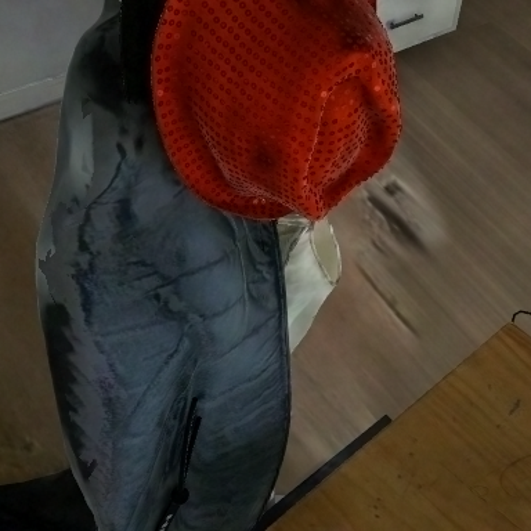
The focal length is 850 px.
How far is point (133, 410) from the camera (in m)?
0.849
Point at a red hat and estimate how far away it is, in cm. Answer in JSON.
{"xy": [299, 136], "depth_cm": 58.3}
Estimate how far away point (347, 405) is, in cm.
210.4
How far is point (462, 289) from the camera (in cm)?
237.7
